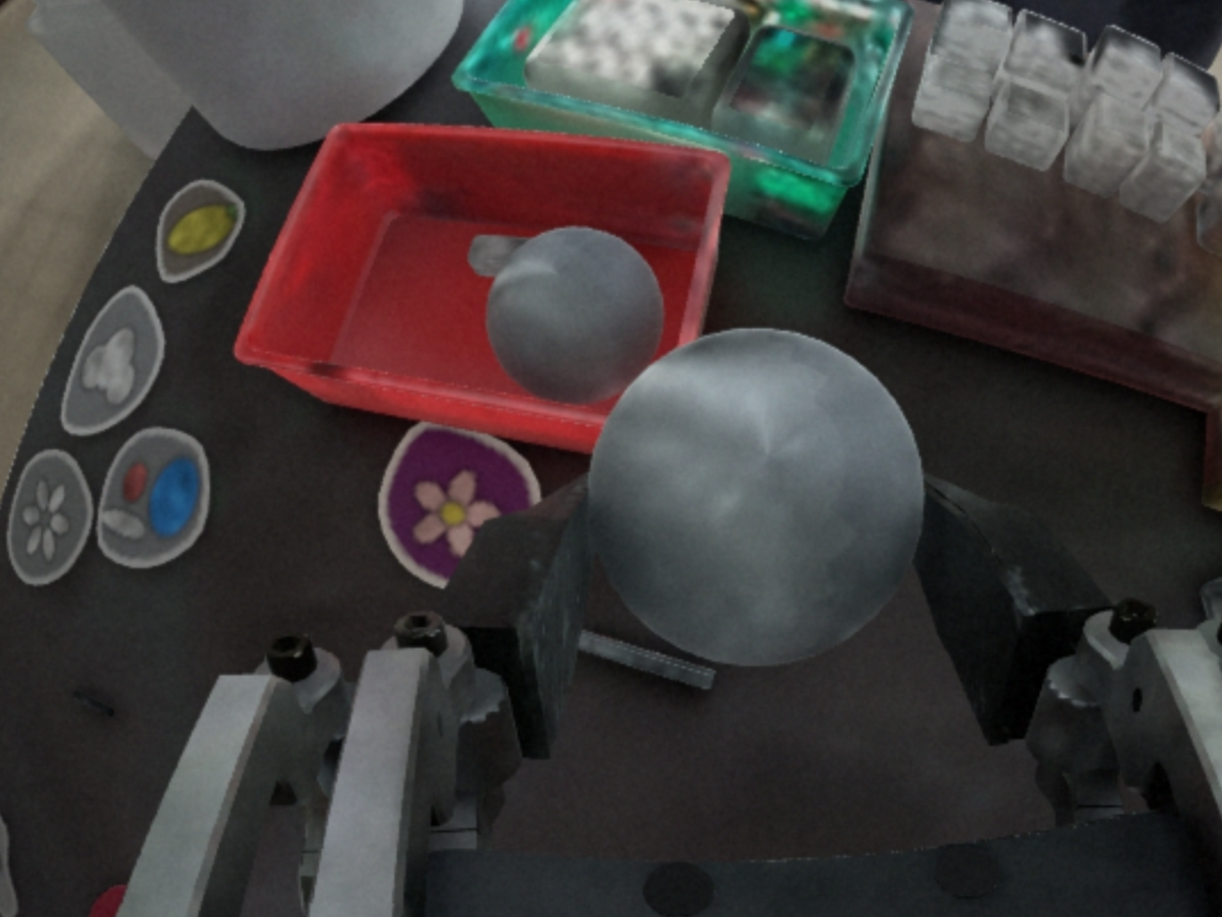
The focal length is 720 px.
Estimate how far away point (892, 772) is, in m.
0.209
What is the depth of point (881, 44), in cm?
24.4
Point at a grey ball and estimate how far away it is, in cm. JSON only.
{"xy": [568, 334], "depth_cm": 19.5}
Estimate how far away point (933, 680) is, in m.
0.216
